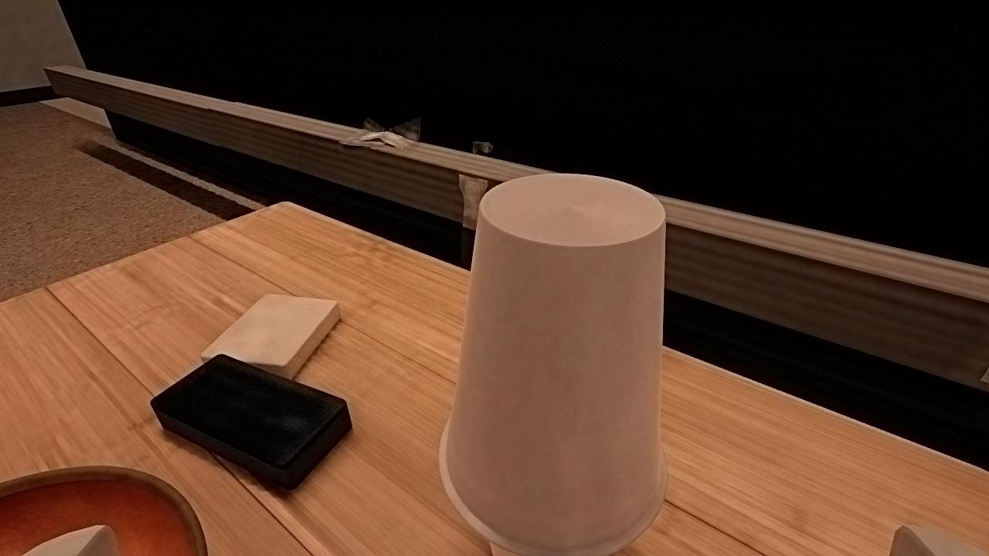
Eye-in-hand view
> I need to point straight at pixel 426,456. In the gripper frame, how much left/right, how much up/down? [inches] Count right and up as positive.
[-1.9, -5.4]
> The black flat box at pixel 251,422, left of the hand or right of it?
left
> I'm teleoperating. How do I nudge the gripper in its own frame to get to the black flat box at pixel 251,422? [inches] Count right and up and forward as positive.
[-6.5, -4.3, 8.5]
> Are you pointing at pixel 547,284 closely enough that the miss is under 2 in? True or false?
True
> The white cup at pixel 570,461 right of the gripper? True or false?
True
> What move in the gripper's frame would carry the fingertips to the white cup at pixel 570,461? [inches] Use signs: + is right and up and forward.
[1.0, -1.5, 2.8]
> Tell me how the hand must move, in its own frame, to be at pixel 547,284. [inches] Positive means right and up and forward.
[0.6, 1.1, 2.5]
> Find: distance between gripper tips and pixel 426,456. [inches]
10.2
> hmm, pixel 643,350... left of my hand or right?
right
